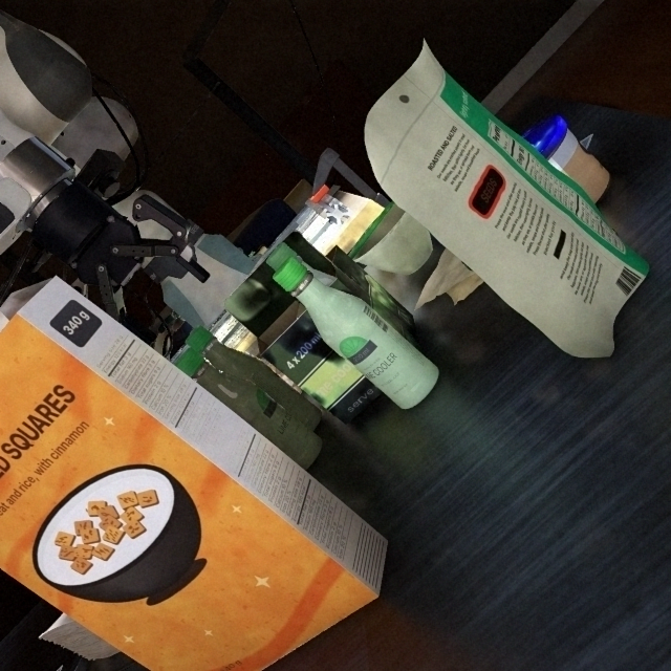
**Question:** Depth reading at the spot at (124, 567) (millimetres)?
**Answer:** about 532 mm

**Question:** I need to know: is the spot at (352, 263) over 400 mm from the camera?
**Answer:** yep

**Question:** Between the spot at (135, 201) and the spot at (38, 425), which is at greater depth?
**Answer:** the spot at (135, 201)

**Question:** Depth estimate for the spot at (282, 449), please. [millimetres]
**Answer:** about 762 mm

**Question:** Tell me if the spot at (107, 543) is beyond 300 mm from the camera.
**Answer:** yep

